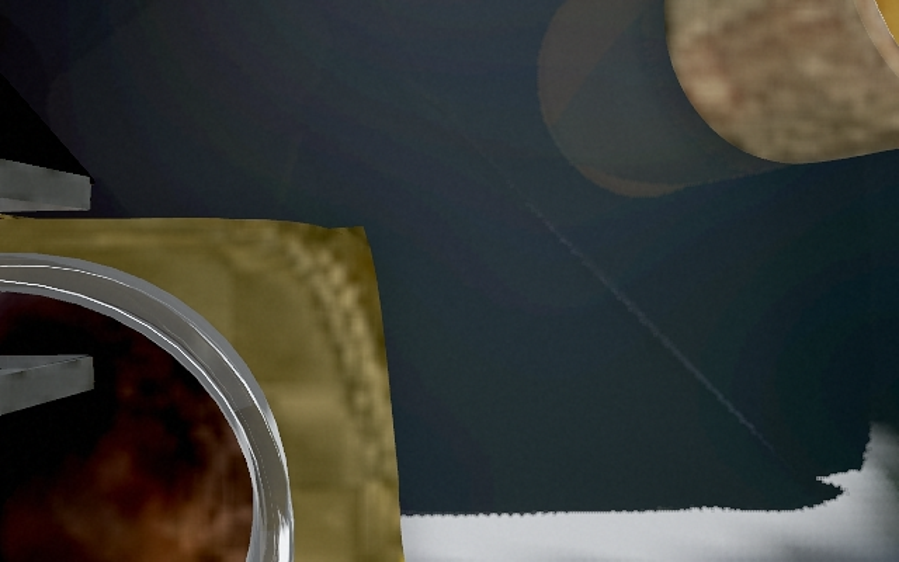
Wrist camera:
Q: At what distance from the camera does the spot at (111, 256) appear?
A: 18.9 cm.
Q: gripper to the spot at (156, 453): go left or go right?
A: Right.
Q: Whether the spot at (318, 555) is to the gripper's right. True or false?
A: True.
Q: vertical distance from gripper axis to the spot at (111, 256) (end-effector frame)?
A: 0.6 cm up.
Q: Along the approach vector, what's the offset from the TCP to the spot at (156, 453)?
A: 1.5 cm.
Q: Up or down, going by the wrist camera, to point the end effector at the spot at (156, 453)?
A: Down.
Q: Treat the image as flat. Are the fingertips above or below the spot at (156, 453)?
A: Above.
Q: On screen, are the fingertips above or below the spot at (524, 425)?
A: Above.
